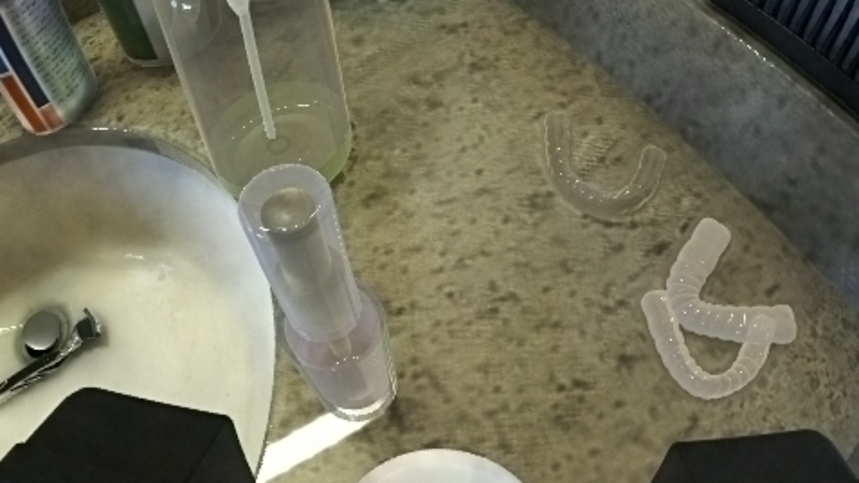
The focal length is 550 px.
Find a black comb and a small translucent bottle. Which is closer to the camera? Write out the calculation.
Black comb: pixel (771, 24), depth ≈ 22.4 cm
Small translucent bottle: pixel (359, 357), depth ≈ 15.1 cm
Comparison: 15.1 < 22.4
Closer to the camera: small translucent bottle
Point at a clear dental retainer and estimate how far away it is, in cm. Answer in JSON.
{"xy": [780, 332], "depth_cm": 20.9}
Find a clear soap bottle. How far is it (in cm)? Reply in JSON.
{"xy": [247, 49], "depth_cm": 19.1}
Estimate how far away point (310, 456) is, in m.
0.195
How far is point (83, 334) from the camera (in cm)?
35.4
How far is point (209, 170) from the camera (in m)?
0.283
